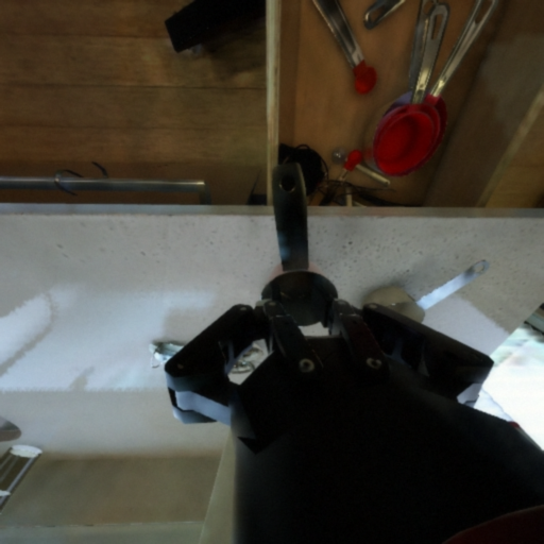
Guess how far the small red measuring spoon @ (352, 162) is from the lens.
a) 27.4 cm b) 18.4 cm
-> a) 27.4 cm
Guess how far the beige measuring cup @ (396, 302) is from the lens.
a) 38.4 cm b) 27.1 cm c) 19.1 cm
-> c) 19.1 cm
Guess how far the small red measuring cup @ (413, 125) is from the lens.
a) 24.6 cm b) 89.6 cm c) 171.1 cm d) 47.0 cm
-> a) 24.6 cm
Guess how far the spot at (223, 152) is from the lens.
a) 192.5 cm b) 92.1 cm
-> b) 92.1 cm
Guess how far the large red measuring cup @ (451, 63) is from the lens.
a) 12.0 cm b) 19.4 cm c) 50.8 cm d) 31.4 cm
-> b) 19.4 cm
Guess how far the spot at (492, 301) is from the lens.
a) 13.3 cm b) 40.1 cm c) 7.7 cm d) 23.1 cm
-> d) 23.1 cm
